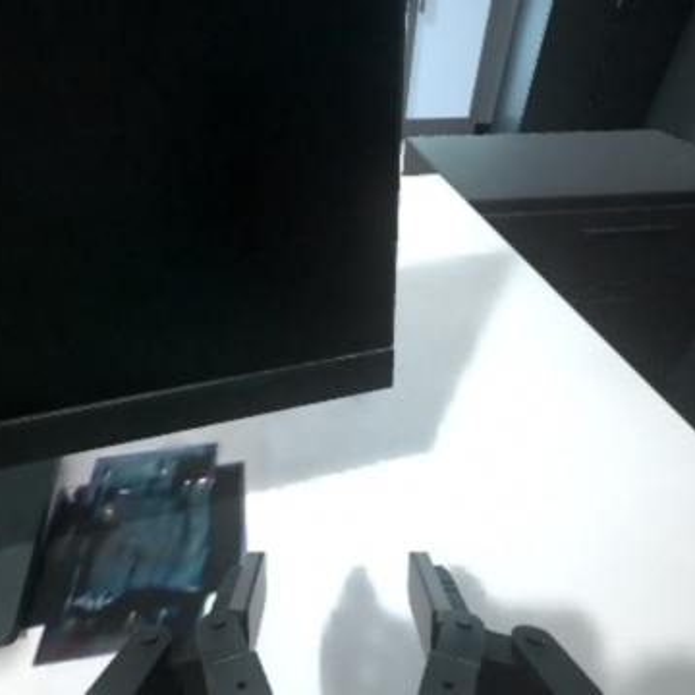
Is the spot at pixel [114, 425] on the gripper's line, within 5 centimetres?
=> no
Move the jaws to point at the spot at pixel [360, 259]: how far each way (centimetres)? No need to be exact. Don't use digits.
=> right one centimetre, up thirteen centimetres
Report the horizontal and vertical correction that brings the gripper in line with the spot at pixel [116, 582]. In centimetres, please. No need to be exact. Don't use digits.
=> left fifteen centimetres, down eight centimetres
